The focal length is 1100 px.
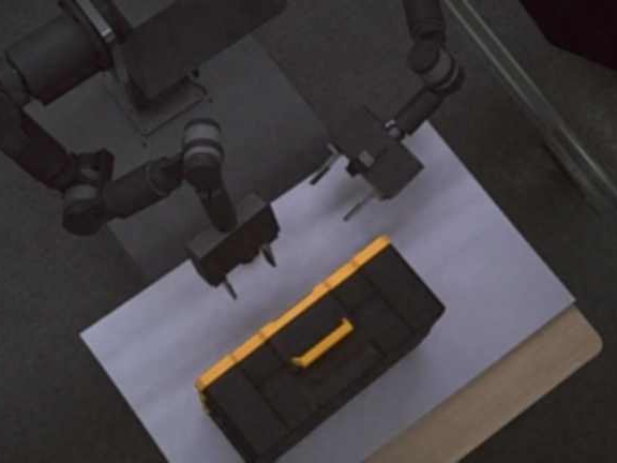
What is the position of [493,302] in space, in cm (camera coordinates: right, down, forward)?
(35.0, 13.5, 208.7)

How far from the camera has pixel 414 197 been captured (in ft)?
7.028

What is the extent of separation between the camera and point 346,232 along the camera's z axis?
2.116 meters

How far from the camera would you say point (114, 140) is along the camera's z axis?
2503 mm

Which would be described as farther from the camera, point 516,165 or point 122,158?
point 516,165

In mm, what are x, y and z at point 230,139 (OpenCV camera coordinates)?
(-179, -211, 2517)

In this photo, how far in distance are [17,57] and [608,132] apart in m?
1.788

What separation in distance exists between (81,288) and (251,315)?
0.807 m

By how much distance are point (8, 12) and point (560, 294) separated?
5.571 ft

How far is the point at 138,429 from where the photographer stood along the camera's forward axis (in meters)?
2.627

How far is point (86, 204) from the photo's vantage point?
1815 millimetres

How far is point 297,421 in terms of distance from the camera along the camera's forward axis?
1702mm

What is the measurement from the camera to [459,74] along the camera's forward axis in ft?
6.326

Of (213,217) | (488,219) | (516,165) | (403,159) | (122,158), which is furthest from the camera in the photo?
(516,165)

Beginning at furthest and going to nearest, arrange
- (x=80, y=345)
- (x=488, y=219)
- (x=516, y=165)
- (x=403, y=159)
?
(x=516, y=165) > (x=80, y=345) > (x=488, y=219) > (x=403, y=159)

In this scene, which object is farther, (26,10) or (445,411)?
(26,10)

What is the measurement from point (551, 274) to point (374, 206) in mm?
361

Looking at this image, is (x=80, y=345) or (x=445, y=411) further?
(x=80, y=345)

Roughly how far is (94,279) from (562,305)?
120.3 cm

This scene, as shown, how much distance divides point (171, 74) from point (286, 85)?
0.798 metres

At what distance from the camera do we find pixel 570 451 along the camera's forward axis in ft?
8.725

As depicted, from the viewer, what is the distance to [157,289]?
206.4 cm

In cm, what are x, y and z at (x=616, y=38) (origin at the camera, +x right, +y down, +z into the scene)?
(79.3, -49.8, 284.6)
